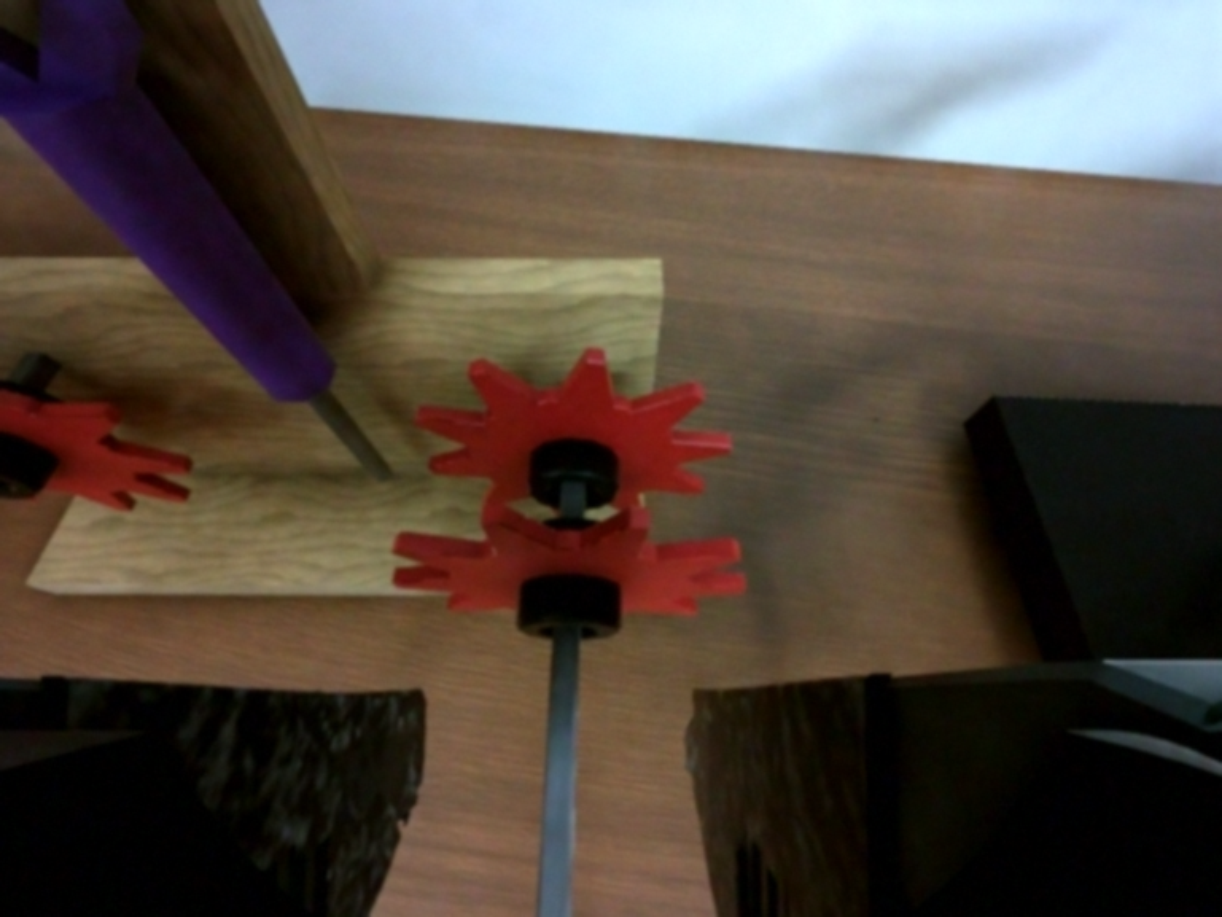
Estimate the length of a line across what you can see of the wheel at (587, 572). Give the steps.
Real size: about 8.3 cm
Endpoints: (394, 568), (744, 576)
Size in pixels = sqrt((744 - 394)^2 + (576 - 568)^2) = 350 px
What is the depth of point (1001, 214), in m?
0.302
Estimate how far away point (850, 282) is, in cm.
27.4
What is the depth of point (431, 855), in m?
0.154
